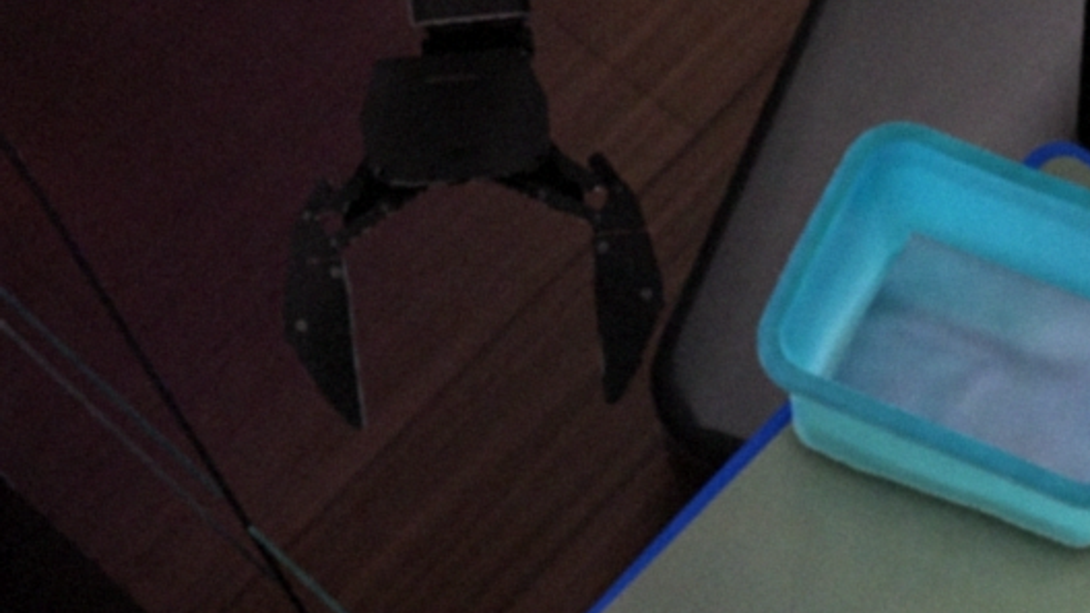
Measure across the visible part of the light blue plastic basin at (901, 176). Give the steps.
Actual size: about 16.2 cm
Edges: (927, 492), (1047, 173)
Apparent size = sqrt((1047 - 927)^2 + (492 - 173)^2) = 341 px
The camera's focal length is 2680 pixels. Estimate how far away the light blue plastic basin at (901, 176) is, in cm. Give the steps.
Depth = focal length * actual size / apparent size = 2680 * 16.2 / 341 = 127.3 cm
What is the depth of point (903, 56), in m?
1.869
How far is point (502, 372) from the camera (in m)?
2.172
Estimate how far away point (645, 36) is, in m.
2.261
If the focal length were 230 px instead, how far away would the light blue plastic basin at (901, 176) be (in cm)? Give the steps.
Depth = focal length * actual size / apparent size = 230 * 16.2 / 341 = 10.9 cm
